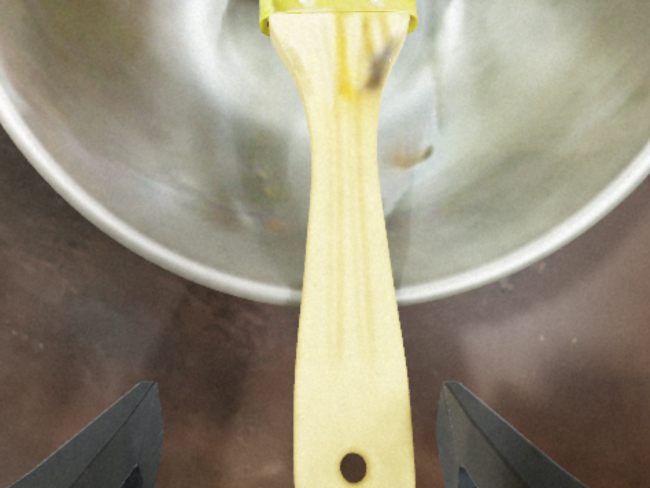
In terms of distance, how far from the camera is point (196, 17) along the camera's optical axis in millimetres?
178

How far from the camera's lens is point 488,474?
0.267ft

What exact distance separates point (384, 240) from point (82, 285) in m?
0.127

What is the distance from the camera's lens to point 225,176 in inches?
6.46

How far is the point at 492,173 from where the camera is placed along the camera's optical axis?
0.154m

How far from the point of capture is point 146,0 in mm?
166

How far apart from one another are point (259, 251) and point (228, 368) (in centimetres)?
7.9

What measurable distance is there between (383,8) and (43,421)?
186 mm

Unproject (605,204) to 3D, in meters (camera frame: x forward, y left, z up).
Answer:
(0.119, -0.060, 0.009)

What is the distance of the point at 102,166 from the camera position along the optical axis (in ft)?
0.423

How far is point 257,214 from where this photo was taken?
154 millimetres

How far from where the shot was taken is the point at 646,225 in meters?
0.199

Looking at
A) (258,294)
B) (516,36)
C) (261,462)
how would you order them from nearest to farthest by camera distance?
(258,294)
(516,36)
(261,462)

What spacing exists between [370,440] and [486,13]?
0.464 feet

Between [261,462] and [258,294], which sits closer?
[258,294]

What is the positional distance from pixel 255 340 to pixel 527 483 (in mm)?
138

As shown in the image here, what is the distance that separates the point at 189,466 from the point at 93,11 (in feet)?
0.530

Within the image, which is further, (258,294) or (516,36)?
(516,36)

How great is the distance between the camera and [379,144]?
0.184 metres

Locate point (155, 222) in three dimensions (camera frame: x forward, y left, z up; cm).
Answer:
(12.5, 4.0, 0.5)

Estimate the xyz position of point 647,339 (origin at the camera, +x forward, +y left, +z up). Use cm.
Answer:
(20.4, -11.7, -3.4)

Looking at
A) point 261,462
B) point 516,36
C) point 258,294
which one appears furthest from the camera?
point 261,462
